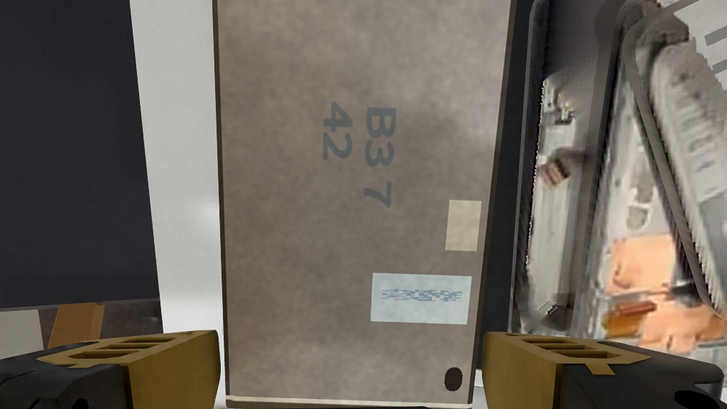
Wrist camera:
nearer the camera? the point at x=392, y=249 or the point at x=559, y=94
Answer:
The point at x=392, y=249
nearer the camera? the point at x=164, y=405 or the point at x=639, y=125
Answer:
The point at x=164, y=405
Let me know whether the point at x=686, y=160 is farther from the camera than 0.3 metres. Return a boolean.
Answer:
False
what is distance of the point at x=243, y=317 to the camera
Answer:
0.148 metres
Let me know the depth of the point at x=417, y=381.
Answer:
0.154 metres
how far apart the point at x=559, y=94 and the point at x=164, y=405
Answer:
0.146 metres
